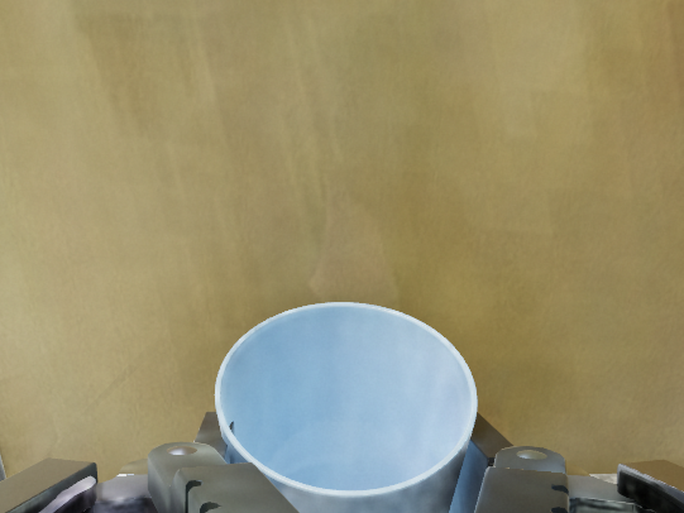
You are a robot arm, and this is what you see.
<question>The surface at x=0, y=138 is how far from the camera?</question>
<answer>Around 202 millimeters.</answer>
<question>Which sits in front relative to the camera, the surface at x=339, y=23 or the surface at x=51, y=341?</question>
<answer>That would be the surface at x=339, y=23.</answer>
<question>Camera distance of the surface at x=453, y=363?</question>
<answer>Its depth is about 183 millimeters.</answer>
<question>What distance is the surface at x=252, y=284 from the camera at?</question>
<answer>Depth: 234 millimeters.</answer>
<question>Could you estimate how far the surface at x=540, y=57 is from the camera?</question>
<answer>Roughly 203 millimeters.</answer>
